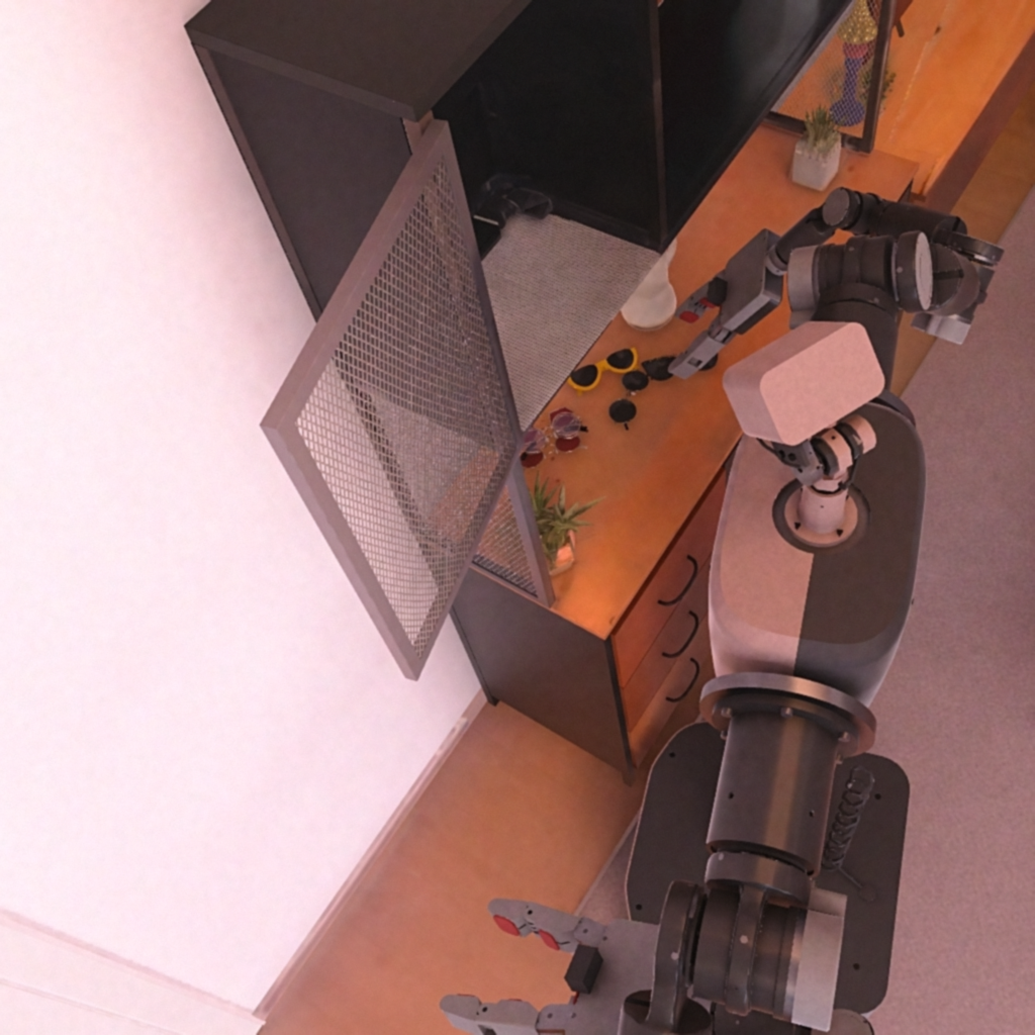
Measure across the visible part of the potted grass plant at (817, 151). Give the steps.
True size ~ 15.9 cm
Edges: (810, 187), (826, 108)
Size in the image = sqrt((826 - 810)**2 + (187 - 108)**2) = 81 px
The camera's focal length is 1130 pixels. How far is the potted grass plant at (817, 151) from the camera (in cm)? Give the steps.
Depth = focal length * true size / size in the image = 1130 * 15.9 / 81 = 221.8 cm
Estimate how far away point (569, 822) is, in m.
2.503
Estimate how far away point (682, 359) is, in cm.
196.8
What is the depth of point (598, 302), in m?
1.578
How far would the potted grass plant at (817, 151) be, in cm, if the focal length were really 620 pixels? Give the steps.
Depth = focal length * true size / size in the image = 620 * 15.9 / 81 = 121.7 cm
